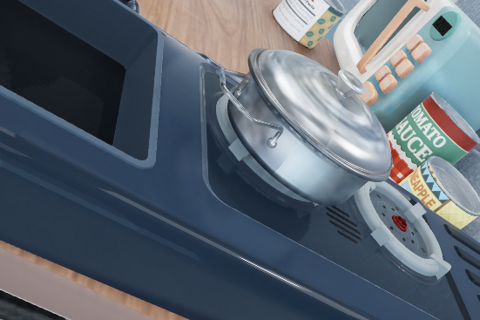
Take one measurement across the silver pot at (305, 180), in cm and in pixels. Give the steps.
Real size ≈ 9.2 cm
Edges: (223, 68), (352, 195)
Size in the image = √((352 − 223)² + (195 − 68)²) = 181 px
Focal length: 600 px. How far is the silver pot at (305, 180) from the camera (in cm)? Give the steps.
Distance from the camera = focal length × real size / size in the image = 600 × 9.2 / 181 = 30.5 cm
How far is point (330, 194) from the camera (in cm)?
30.3
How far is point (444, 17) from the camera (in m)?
0.590
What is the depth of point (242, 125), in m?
0.299
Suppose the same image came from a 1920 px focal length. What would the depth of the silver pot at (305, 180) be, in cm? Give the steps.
Distance from the camera = focal length × real size / size in the image = 1920 × 9.2 / 181 = 97.6 cm
